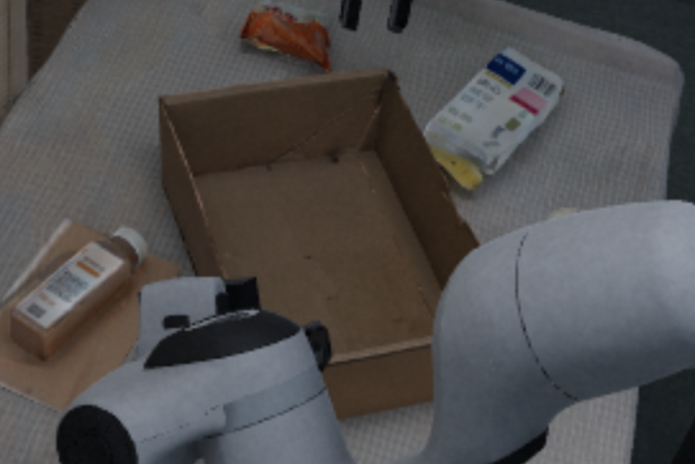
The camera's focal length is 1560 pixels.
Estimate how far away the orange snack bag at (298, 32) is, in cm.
190.5
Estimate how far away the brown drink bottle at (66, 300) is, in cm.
157.0
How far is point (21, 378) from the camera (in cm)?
150.3
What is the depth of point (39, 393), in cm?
149.5
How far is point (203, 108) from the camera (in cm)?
165.5
